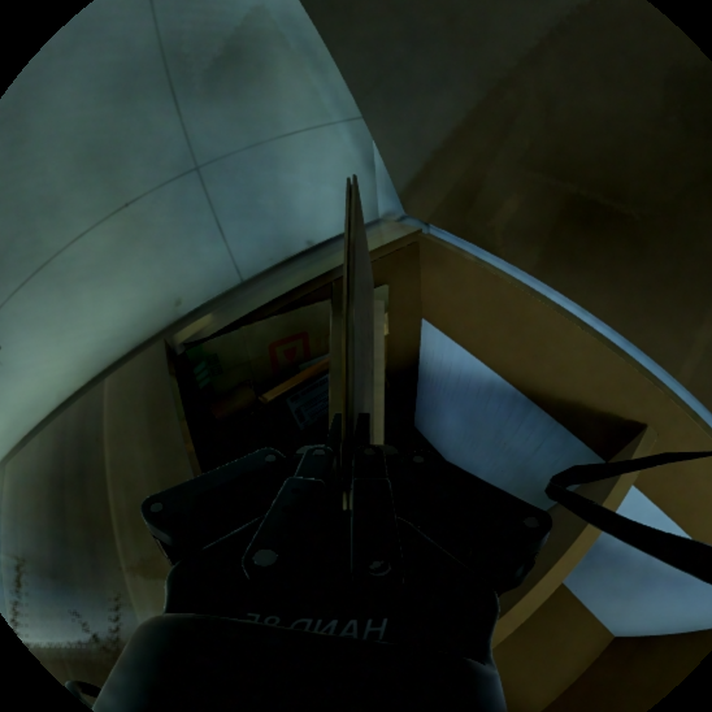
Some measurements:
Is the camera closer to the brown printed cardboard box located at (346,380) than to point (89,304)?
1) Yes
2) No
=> 1
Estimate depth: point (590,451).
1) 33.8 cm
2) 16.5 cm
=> 1
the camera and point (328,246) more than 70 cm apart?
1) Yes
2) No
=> 2
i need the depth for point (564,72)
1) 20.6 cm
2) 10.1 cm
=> 2
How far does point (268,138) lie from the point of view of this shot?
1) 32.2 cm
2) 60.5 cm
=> 1
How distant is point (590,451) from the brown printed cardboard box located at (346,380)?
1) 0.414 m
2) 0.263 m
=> 1
